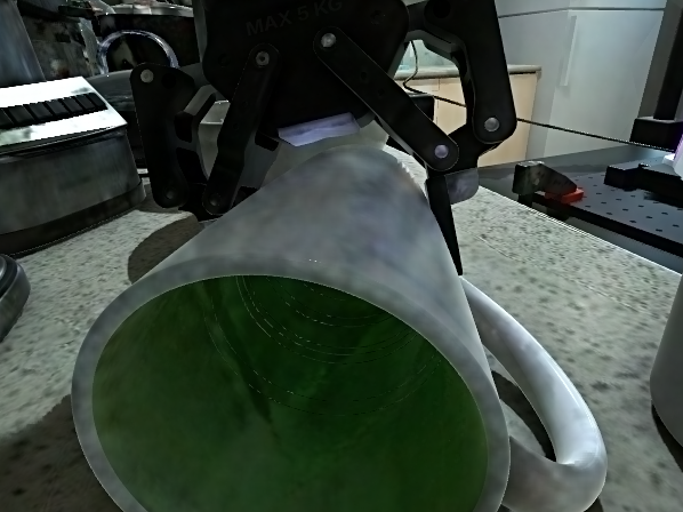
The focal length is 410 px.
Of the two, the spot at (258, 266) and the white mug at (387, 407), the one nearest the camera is the spot at (258, 266).
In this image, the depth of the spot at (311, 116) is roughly 15.4 centimetres.
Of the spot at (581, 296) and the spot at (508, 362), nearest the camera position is the spot at (508, 362).
